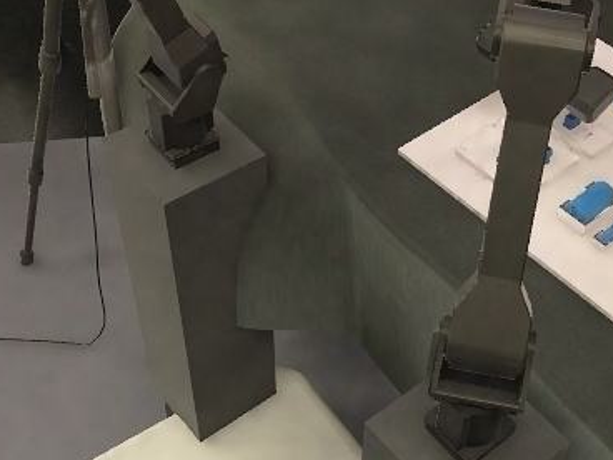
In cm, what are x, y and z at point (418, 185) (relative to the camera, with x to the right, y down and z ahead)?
(13.4, -5.3, 113.8)

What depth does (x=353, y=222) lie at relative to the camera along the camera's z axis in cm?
118.2

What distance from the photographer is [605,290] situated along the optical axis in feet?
3.341

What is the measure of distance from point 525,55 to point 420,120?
1.529 feet

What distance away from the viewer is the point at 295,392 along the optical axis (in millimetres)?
1562

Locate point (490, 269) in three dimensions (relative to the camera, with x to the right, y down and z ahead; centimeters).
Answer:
(15.6, 3.3, 80.7)

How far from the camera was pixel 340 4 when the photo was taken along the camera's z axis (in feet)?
4.557

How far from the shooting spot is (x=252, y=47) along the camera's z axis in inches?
51.74

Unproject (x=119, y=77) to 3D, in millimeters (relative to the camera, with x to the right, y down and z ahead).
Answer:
(-265, -219, 1416)

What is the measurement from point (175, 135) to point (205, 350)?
35.3cm

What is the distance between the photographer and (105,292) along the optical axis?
6.525ft

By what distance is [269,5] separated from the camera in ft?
4.539

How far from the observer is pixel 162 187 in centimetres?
113.9

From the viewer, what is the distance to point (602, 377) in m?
0.949

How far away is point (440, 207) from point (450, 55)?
0.293 meters

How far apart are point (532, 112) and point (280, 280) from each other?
1.929ft
